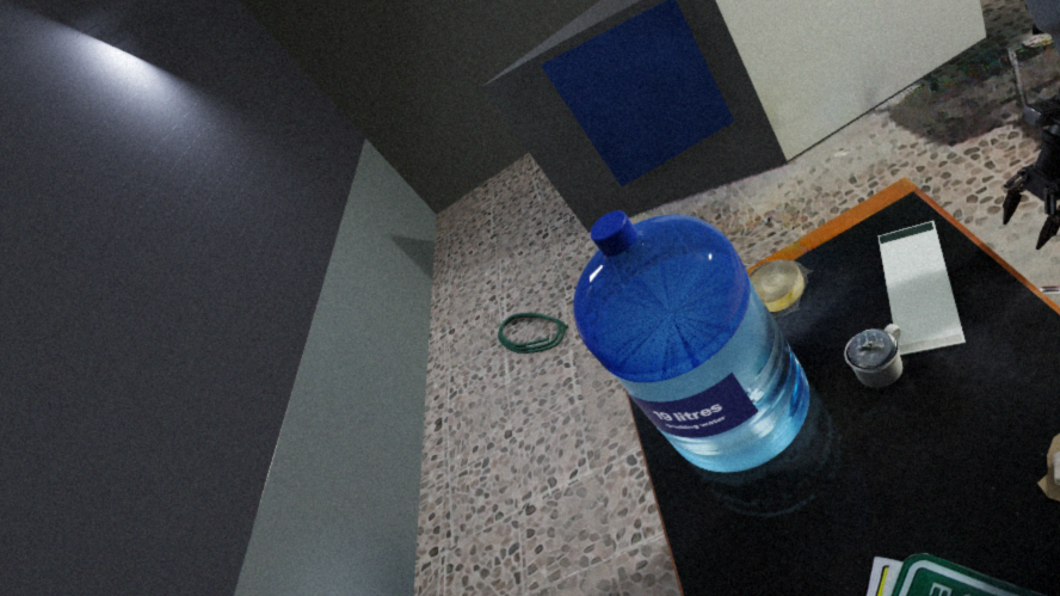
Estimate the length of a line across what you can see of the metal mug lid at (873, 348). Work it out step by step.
True span ~ 7.3 cm
Endpoints: (849, 348), (897, 348)
Apparent span = 897 - 849 = 48 px
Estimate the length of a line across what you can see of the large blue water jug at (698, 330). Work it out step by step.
True span ~ 24.3 cm
Endpoints: (616, 378), (759, 296)
Apparent span = sqrt((759 - 616)**2 + (378 - 296)**2) = 165 px
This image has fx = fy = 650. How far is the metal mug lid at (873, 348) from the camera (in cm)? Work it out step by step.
Distance from the camera = focal length * true span / apparent span = 650 * 7.3 / 48 = 98.9 cm
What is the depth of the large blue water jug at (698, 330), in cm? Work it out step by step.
Distance from the camera = focal length * true span / apparent span = 650 * 24.3 / 165 = 95.7 cm
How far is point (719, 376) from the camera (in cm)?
93.0
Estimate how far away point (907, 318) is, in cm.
111.8
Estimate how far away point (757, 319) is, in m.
0.95
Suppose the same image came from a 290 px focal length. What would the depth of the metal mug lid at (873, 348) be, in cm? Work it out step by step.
Distance from the camera = focal length * true span / apparent span = 290 * 7.3 / 48 = 44.1 cm
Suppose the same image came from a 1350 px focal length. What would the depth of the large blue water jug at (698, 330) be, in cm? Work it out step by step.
Distance from the camera = focal length * true span / apparent span = 1350 * 24.3 / 165 = 198.8 cm
